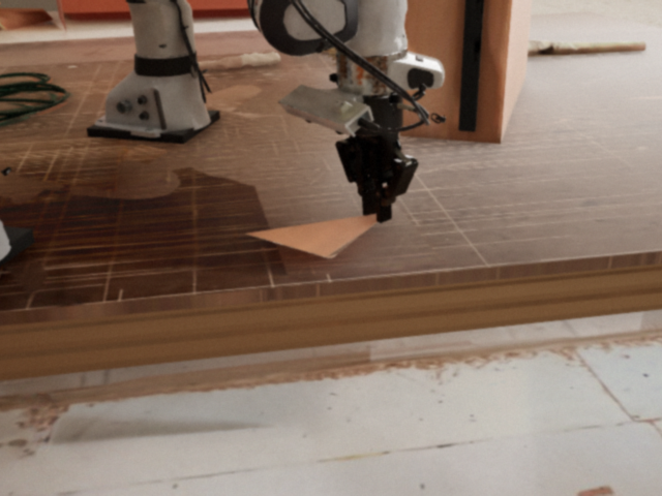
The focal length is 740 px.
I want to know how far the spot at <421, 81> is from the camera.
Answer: 89 cm
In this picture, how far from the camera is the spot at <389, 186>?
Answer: 95 cm
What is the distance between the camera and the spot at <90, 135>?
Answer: 142 cm
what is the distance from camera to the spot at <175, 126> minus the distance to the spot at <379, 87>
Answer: 50 cm
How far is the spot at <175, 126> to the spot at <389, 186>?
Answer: 59 cm
